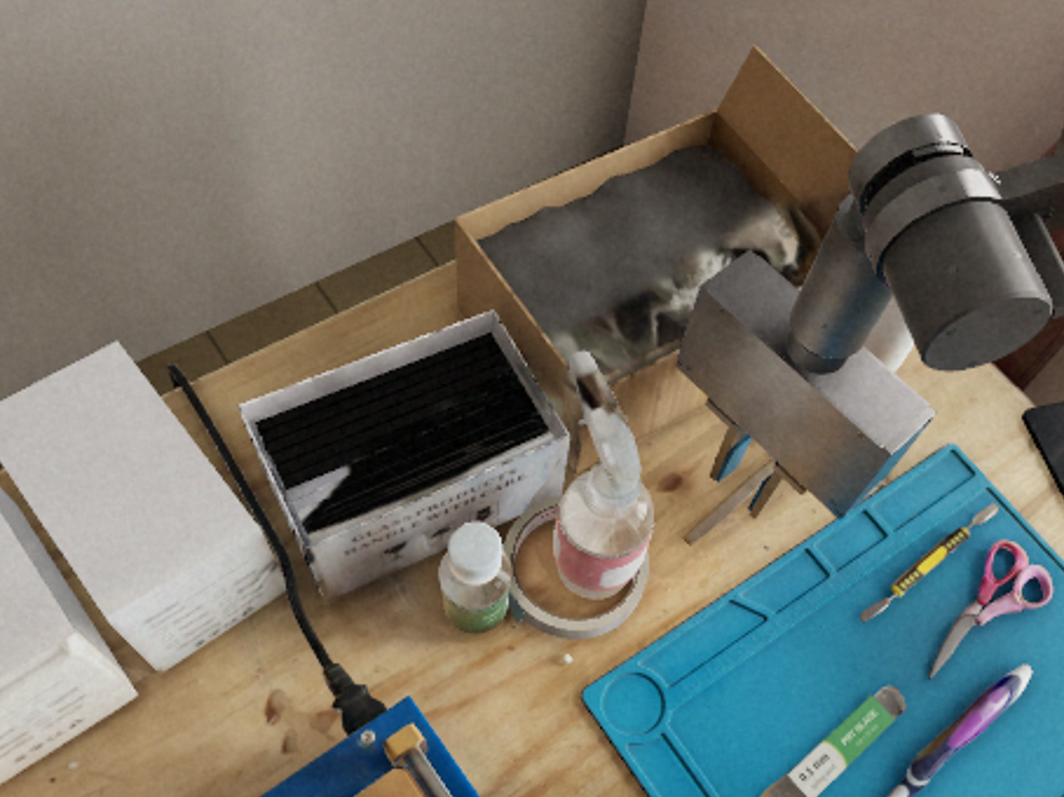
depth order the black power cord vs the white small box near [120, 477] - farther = black power cord
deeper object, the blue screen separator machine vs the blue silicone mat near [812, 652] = blue silicone mat
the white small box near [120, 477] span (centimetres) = 19
